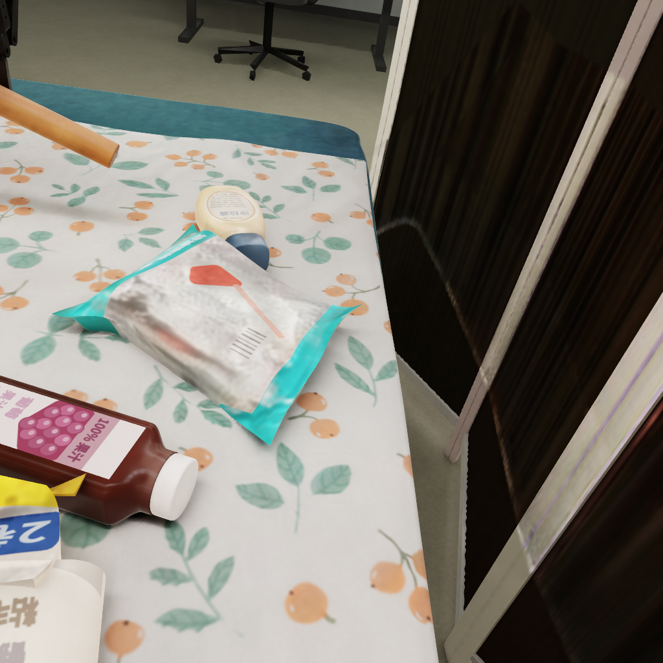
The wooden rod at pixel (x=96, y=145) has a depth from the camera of 0.550m.
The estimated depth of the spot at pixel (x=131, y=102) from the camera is 0.931m.
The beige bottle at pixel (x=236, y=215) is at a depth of 0.601m.
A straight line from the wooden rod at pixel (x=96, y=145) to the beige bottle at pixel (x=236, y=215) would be 0.149m long.
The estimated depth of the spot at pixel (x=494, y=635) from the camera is 0.877m.
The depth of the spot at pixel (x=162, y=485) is 0.343m.
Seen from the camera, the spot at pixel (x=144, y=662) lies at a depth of 0.300m.
